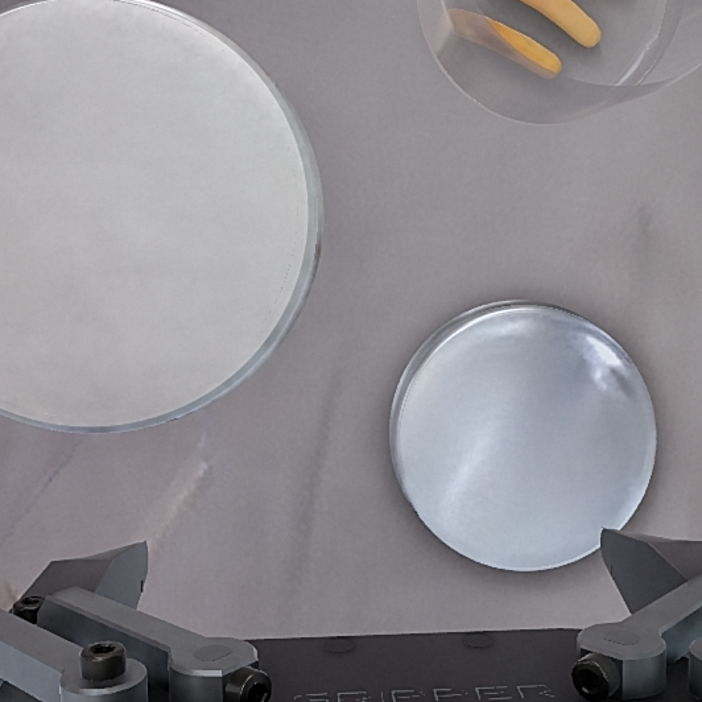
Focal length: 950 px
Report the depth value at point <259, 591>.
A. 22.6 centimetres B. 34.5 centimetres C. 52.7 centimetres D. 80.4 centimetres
B.
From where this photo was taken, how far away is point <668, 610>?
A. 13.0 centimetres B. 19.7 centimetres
A.
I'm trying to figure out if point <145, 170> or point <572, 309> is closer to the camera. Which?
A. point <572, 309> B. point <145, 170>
B.
